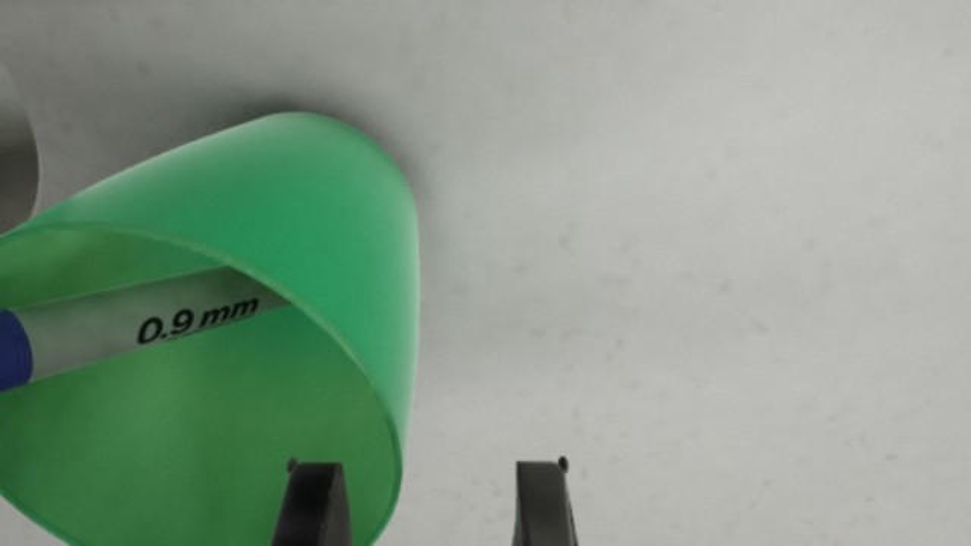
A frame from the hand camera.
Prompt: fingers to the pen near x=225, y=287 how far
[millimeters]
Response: 59 millimeters

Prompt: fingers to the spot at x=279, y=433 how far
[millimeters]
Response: 65 millimeters

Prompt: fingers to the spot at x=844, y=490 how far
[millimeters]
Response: 149 millimeters

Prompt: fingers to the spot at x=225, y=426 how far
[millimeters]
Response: 72 millimeters

